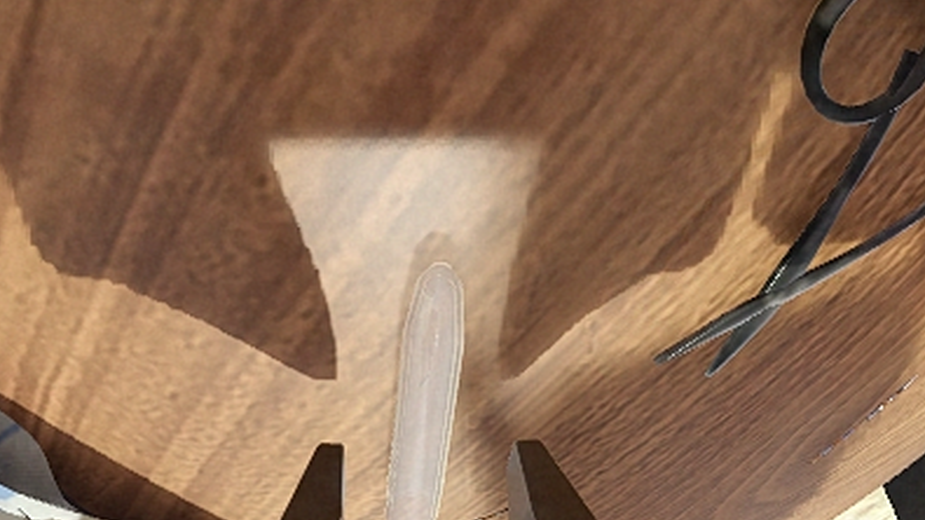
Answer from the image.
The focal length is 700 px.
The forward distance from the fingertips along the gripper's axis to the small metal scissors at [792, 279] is 1.0 cm.
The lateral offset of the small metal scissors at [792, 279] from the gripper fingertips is 6.0 cm to the right.
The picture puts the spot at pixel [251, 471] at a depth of 13.3 cm.
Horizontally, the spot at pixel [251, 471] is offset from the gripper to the left.
